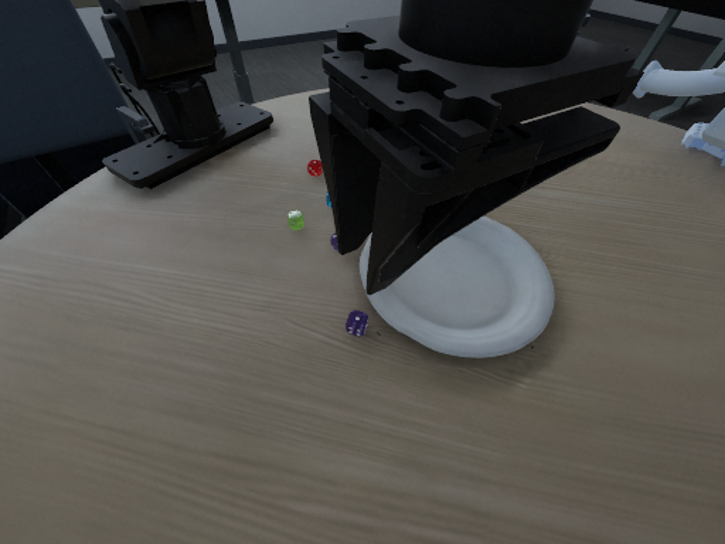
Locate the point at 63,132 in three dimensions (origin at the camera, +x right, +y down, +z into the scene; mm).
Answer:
(-582, -271, 584)

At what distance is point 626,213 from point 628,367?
19.6 centimetres

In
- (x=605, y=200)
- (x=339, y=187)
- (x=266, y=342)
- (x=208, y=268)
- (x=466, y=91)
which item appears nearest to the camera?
(x=466, y=91)

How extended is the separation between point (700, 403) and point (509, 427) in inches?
5.24

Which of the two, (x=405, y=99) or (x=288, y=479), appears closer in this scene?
(x=405, y=99)

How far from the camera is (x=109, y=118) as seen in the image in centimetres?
61.1

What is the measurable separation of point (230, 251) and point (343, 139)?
0.618 feet

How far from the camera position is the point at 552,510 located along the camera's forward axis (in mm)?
160

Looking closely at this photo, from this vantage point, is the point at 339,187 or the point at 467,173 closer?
the point at 467,173

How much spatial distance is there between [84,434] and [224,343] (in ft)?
0.29

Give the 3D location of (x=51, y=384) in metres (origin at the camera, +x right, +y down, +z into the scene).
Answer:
(-0.201, 0.073, 0.195)

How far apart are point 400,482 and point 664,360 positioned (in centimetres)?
21.0

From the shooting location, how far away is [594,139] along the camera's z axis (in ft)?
0.37

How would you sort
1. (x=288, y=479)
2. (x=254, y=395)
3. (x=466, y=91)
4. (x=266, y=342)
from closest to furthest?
(x=466, y=91) < (x=288, y=479) < (x=254, y=395) < (x=266, y=342)

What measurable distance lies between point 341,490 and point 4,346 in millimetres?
252

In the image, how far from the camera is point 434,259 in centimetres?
27.0

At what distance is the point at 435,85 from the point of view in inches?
3.30

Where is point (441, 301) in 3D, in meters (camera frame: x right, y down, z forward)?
(0.063, 0.023, 0.242)

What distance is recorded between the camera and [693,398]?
200 mm

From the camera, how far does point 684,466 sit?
17.5cm

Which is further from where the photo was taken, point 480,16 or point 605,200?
point 605,200

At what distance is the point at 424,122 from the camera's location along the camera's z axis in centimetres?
8.1

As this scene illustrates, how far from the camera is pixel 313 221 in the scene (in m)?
0.30
